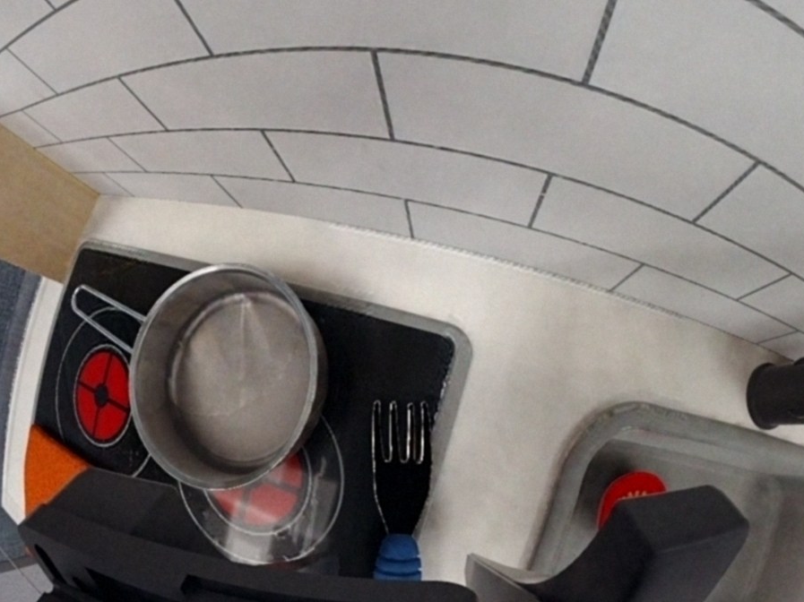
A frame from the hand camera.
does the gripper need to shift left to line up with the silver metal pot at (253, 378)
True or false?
True

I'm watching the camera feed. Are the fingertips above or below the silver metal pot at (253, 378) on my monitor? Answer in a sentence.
The fingertips appear below the silver metal pot at (253, 378) in the image.

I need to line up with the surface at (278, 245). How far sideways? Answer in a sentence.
The left/right displacement of the surface at (278, 245) relative to the tool tip is 2.6 in left.

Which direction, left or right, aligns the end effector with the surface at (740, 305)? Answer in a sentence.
For alignment with the surface at (740, 305), the direction of travel is right.

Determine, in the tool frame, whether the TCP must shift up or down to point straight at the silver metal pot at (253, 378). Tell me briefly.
It's up in the gripper's frame.

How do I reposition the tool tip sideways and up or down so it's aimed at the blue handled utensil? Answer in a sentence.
To point right at the blue handled utensil, I need to shift 0.1 in left and 0.4 in up.

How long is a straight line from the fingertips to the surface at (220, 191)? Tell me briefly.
The surface at (220, 191) lies roughly 7.7 in from the fingertips.

